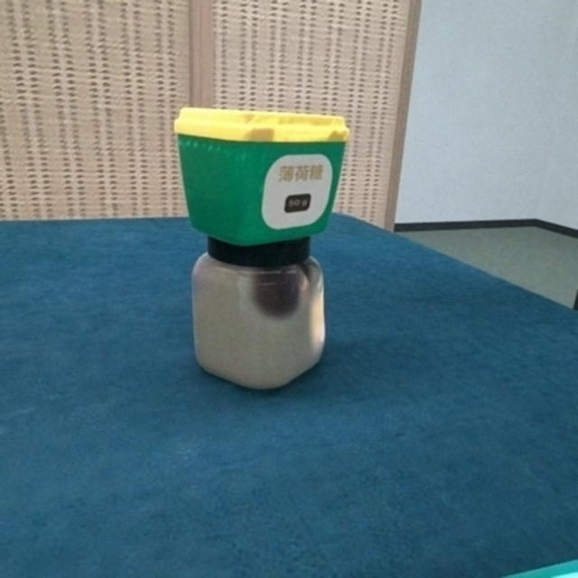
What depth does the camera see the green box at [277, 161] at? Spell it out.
Two hundred sixty-eight millimetres.
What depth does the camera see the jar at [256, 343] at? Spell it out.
Three hundred six millimetres.
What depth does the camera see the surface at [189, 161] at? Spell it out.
Two hundred eighty-five millimetres.
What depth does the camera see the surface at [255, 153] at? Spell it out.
Two hundred fifty-seven millimetres.
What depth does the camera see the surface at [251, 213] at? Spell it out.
Two hundred seventy-two millimetres.
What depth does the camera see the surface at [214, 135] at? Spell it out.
Two hundred sixty millimetres.
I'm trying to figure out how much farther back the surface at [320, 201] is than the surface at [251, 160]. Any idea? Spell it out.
Forty-four millimetres.
